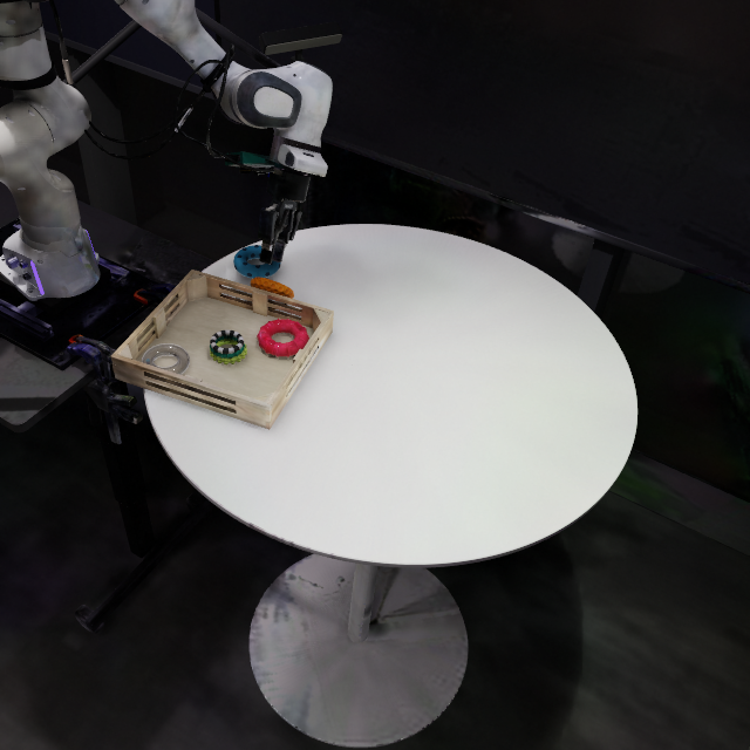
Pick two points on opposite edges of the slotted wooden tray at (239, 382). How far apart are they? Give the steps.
Real span: about 31.1 cm
Edges: (145, 319), (306, 372)
Span in the image = sqrt((306 - 145)^2 + (372 - 319)^2) = 169 px
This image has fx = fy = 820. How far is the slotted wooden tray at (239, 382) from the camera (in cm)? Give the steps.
Depth = focal length * real span / span in the image = 820 * 31.1 / 169 = 150.9 cm
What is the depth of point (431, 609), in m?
2.347
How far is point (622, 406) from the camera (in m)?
1.501
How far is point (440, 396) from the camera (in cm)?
148.0
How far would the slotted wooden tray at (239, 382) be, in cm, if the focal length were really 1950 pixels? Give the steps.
Depth = focal length * real span / span in the image = 1950 * 31.1 / 169 = 358.8 cm
